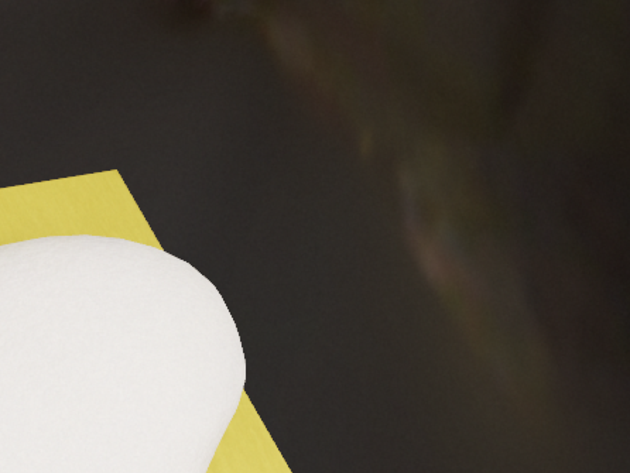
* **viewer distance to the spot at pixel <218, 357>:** 0.755 meters.
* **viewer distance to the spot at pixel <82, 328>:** 0.726 meters.
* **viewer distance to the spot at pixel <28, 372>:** 0.702 meters.
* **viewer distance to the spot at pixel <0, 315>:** 0.719 meters.
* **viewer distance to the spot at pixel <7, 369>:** 0.700 meters.
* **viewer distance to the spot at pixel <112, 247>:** 0.774 meters.
